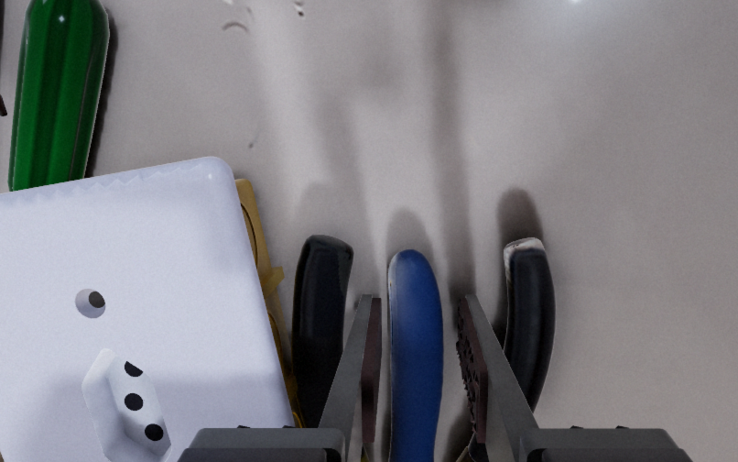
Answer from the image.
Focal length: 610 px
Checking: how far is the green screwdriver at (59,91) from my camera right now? 17.8 centimeters
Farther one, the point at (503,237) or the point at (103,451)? the point at (503,237)
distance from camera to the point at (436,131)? 18.6 centimeters
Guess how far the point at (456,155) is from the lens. 18.7 centimeters
